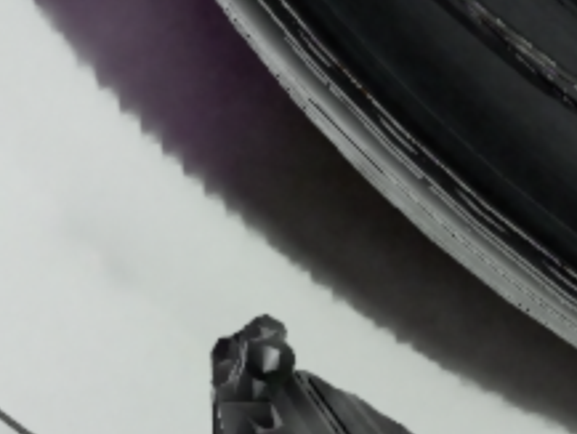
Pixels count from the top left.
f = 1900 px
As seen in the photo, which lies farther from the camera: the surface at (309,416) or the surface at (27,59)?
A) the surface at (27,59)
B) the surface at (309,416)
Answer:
A
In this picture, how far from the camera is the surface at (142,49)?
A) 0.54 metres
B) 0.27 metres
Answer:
B
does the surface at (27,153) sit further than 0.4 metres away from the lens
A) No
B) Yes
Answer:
A
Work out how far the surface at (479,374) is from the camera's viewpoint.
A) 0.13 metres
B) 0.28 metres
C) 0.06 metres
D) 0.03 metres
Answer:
B
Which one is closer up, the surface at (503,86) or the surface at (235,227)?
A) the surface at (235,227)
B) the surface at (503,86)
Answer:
B
